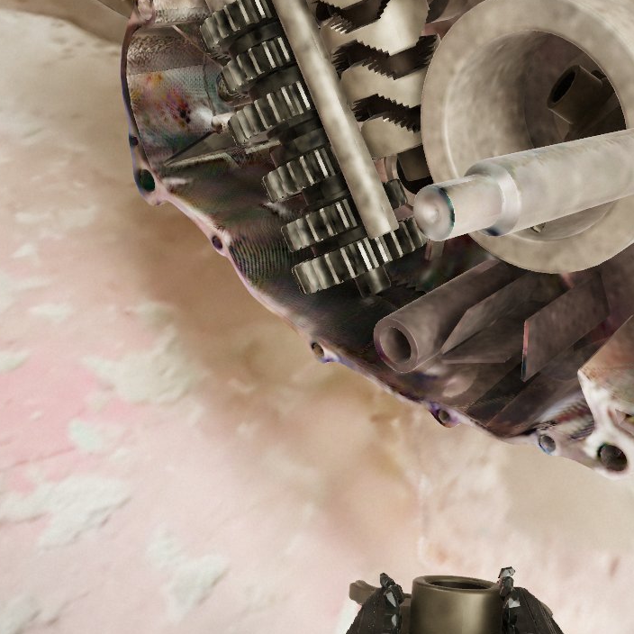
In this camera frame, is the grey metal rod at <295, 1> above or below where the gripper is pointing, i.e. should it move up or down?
up

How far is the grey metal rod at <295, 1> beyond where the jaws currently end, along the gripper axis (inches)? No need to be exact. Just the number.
7

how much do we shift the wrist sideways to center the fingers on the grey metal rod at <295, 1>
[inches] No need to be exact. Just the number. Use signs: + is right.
-2

